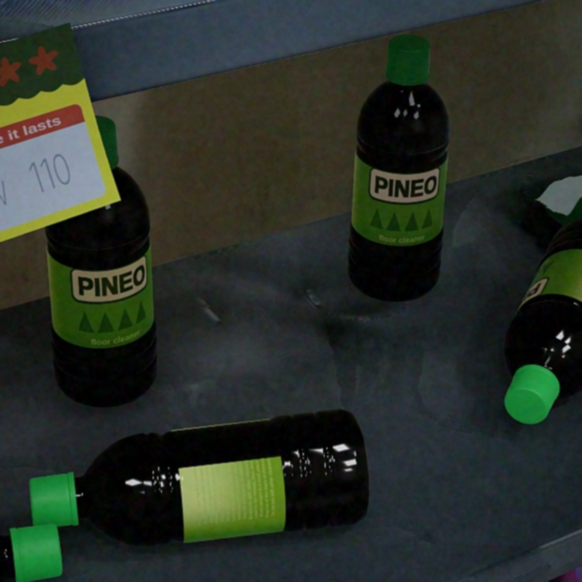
Does the surface at (425, 109) or the black bottle seen at (148, 482) sit farther from the camera? Tell me briefly. Answer: My answer is the surface at (425, 109).
What's the camera's distance to the surface at (408, 42)? Tell me briefly. Answer: The depth is 1005 mm.
Along the viewing direction, how far away is the surface at (230, 485)? Tell me briefly. Answer: It's 837 mm away.
Would you say the surface at (173, 524) sits under 1400 mm away from the camera? (yes/no) Answer: Yes.
Tell me how far into the scene the surface at (423, 178) sits, measured from the camera. Tell me briefly. Answer: 1029 mm from the camera.
What's the as-the-crow-flies distance from the black bottle seen at (148, 482) to the surface at (127, 501)? Tell me briefly. Answer: Just about 16 mm.
distance camera the surface at (127, 501)
Tell me briefly. Answer: 830 mm from the camera.
How far away from the viewer does the surface at (322, 491) sit? Tell me briefly. Answer: Its depth is about 844 mm.
